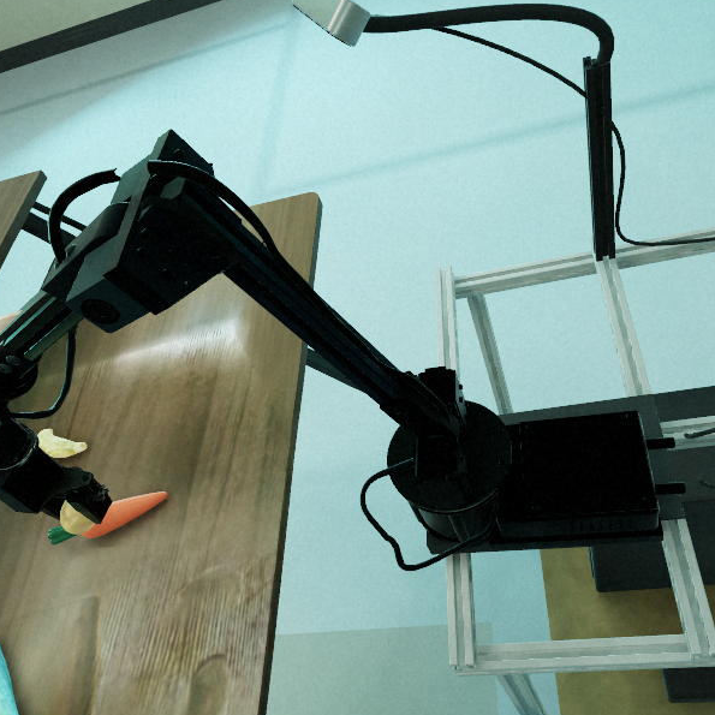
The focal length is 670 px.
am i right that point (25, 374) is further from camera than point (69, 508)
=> no
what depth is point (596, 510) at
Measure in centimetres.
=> I'd say 49.5 cm.
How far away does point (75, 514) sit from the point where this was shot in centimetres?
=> Somewhere near 61.6 cm.
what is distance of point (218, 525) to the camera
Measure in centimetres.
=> Depth: 67.1 cm.
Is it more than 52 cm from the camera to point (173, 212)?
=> no
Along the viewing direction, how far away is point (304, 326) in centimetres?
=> It's about 41.2 cm away.
